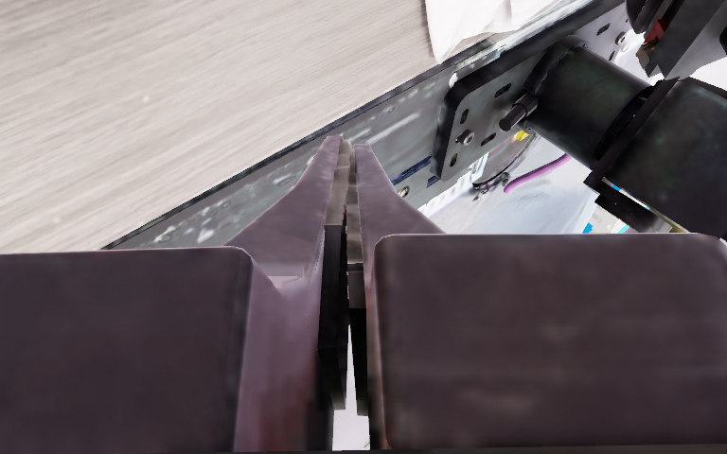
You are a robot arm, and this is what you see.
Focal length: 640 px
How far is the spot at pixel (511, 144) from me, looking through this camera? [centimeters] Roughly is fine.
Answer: From where the picture was taken, the spot at pixel (511, 144) is about 50 centimeters away.
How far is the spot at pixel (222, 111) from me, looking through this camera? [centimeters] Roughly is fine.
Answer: From where the picture was taken, the spot at pixel (222, 111) is about 25 centimeters away.
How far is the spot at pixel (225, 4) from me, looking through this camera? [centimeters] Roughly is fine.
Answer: From where the picture was taken, the spot at pixel (225, 4) is about 22 centimeters away.
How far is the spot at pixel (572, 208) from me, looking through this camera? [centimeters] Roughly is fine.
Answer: From where the picture was taken, the spot at pixel (572, 208) is about 75 centimeters away.
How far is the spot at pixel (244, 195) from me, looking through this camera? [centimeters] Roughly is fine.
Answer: From where the picture was taken, the spot at pixel (244, 195) is about 29 centimeters away.
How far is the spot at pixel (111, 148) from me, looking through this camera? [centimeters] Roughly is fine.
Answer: From where the picture was taken, the spot at pixel (111, 148) is about 22 centimeters away.
